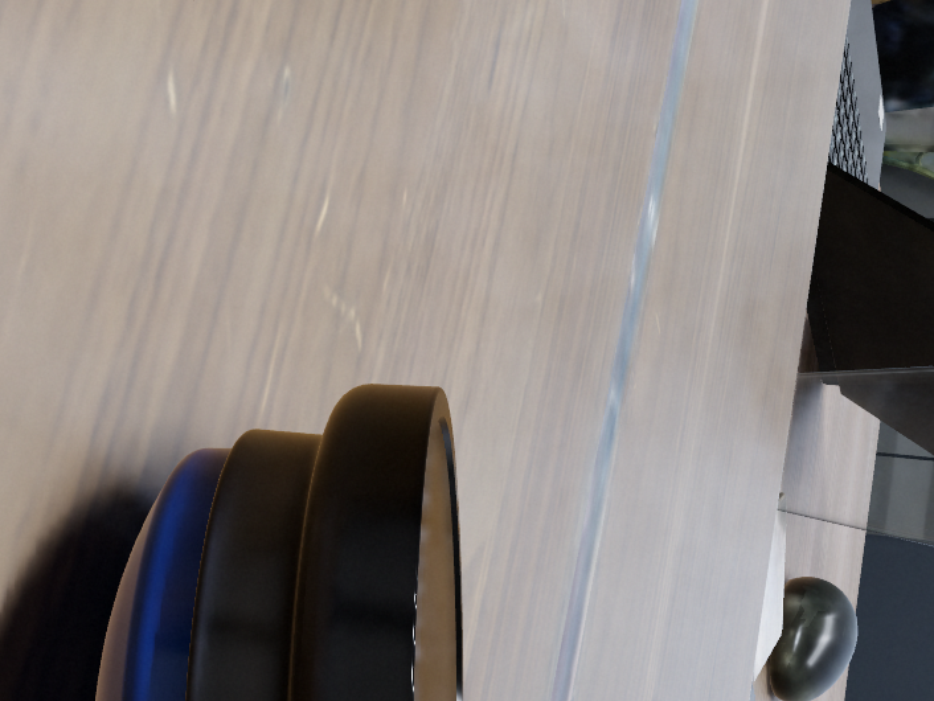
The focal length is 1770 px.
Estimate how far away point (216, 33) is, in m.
0.242
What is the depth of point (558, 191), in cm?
39.6
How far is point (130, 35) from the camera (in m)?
0.221
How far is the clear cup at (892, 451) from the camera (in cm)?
81.1
